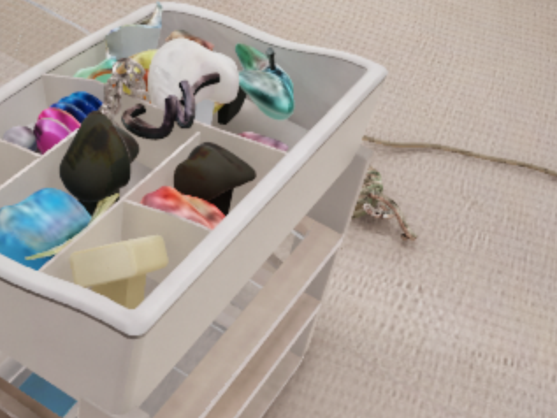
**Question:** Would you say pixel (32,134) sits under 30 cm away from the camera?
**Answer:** no

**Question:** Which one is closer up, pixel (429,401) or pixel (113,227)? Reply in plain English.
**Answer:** That's pixel (113,227).

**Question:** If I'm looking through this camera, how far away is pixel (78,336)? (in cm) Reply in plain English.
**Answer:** Roughly 32.0 cm.

